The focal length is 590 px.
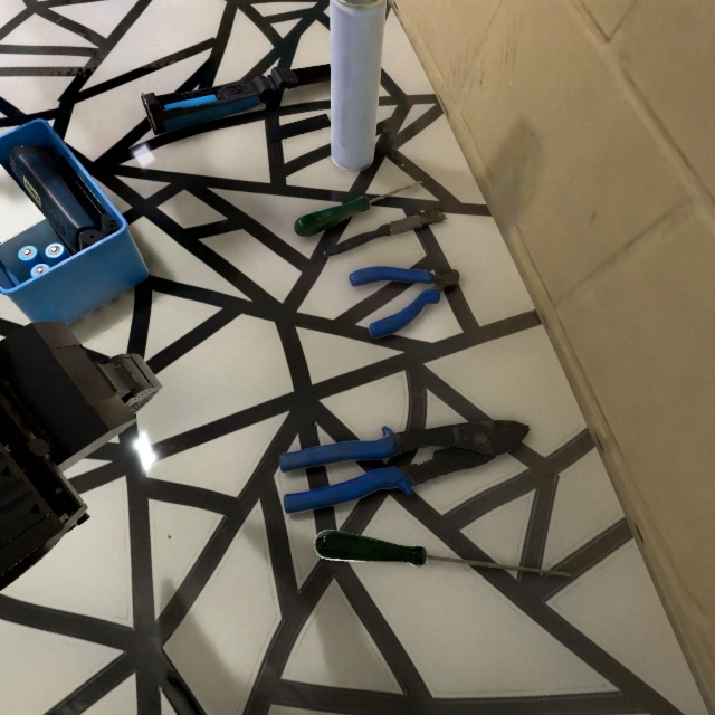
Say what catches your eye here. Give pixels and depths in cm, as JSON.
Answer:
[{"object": "white spray can", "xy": [360, 106], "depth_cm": 63.5}, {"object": "green handled screwdriver", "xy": [416, 556], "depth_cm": 51.2}, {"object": "blue handled pliers", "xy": [491, 438], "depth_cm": 56.8}, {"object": "work light", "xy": [177, 118], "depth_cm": 72.4}, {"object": "black battery cover", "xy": [275, 134], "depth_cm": 74.3}]

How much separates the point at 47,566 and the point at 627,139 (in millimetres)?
622

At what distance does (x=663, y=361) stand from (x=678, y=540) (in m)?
0.154

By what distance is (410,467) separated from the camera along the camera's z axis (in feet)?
1.824

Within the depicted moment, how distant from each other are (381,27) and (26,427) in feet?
1.658

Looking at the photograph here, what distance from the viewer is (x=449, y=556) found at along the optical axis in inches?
20.88

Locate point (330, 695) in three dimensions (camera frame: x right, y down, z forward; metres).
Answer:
(-0.022, 0.273, 0.480)

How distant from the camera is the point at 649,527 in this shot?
0.537 meters

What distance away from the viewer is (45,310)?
0.579 metres

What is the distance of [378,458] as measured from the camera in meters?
0.556

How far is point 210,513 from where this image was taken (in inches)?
21.25

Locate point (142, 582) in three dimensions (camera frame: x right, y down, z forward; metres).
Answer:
(-0.186, 0.194, 0.512)

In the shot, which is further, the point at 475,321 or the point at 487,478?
the point at 475,321

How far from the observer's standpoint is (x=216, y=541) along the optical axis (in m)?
0.529

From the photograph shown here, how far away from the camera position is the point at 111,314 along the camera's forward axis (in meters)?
0.626

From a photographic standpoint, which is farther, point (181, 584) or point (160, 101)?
point (160, 101)

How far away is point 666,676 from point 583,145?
0.470m

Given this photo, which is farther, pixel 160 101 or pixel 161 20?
pixel 161 20
